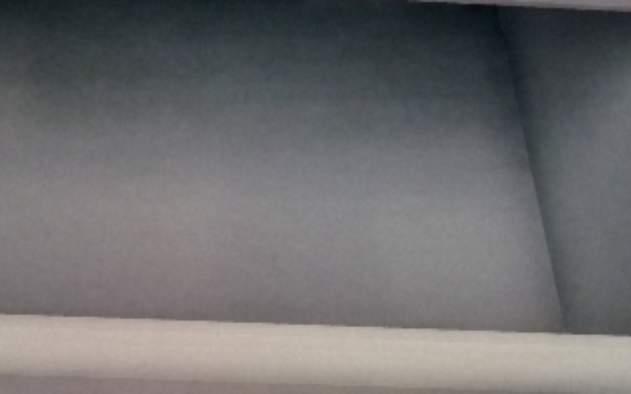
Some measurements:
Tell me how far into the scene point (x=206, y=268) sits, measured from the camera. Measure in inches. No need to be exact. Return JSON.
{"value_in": 5}

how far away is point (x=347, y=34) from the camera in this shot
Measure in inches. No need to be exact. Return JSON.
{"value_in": 6}

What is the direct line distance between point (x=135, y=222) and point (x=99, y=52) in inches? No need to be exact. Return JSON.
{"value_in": 1}

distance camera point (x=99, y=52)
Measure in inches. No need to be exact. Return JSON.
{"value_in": 6}

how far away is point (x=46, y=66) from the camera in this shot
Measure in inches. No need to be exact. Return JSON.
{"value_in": 5}

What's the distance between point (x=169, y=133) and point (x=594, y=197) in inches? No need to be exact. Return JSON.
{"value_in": 2}

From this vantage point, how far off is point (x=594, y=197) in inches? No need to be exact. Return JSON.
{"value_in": 5}

